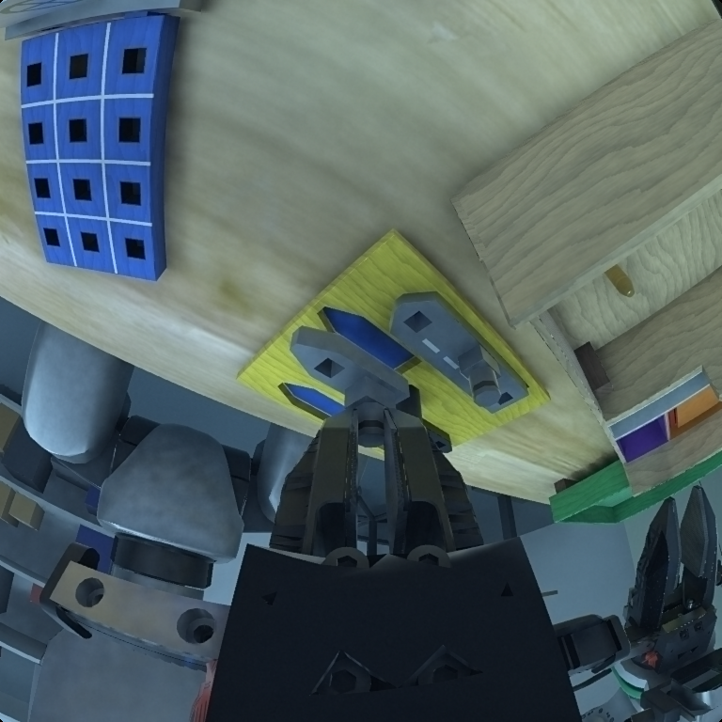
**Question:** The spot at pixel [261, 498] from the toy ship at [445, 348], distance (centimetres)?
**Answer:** roughly 24.2 cm

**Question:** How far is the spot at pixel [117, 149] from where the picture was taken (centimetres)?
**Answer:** roughly 7.6 cm

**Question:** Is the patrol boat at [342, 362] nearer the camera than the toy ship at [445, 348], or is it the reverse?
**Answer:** the patrol boat

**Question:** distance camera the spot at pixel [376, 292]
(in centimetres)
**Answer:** roughly 12.1 cm

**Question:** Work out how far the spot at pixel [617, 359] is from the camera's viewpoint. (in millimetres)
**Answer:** roughly 134 mm

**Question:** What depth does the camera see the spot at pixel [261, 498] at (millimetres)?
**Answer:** roughly 295 mm

